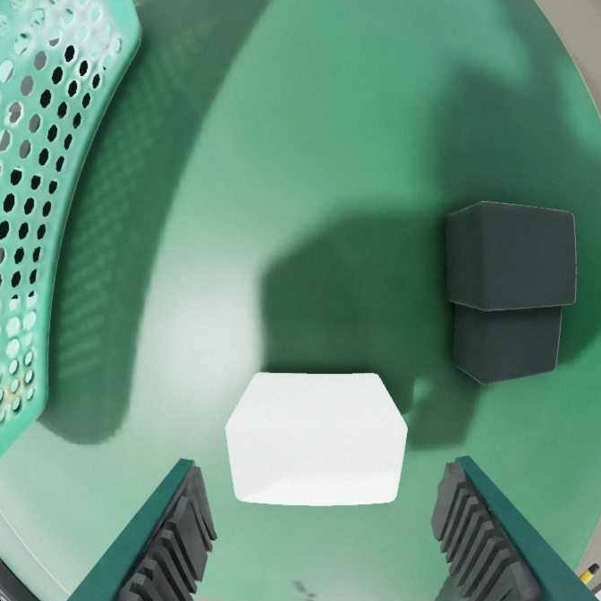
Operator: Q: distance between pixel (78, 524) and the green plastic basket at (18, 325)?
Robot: 0.17 m
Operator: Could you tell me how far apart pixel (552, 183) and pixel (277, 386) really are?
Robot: 0.16 m
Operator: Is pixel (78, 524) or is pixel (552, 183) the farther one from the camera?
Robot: pixel (78, 524)
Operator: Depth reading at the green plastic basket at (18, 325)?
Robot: 0.09 m
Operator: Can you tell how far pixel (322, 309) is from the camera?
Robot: 0.12 m
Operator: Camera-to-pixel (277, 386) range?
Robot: 0.10 m
